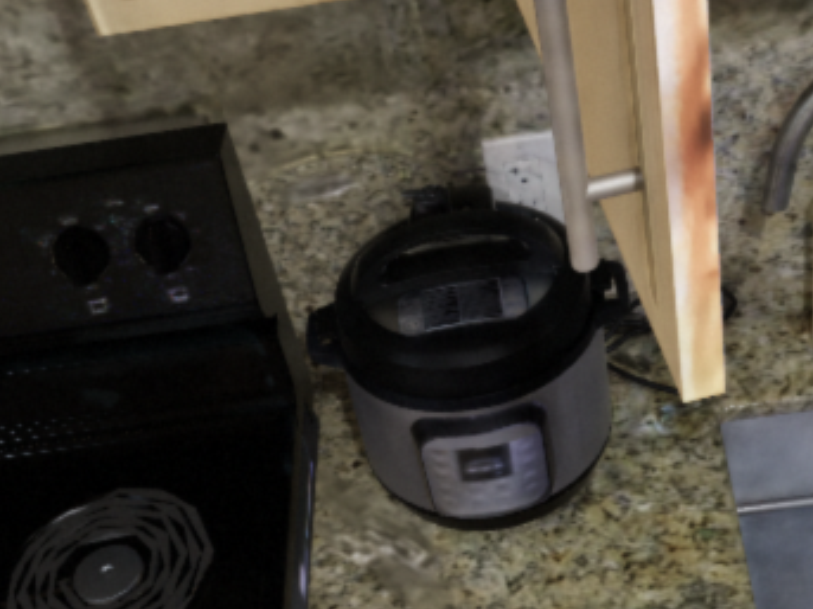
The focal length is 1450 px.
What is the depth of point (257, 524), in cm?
132.0
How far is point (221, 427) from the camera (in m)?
1.410
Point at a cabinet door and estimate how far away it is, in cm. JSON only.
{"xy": [622, 100], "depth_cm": 58.7}
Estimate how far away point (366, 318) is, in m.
1.230
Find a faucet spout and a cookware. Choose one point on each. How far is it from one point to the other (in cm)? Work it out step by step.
Faucet spout: pixel (792, 126), depth ≈ 120.9 cm
Cookware: pixel (397, 316), depth ≈ 122.8 cm
Gap in the image plane ≈ 36.6 cm
Depth gap = 122.8 - 120.9 = 1.9 cm
Total distance = √(gap in the image plane² + depth gap²) = √(36.6² + 1.9²) = 36.6 cm
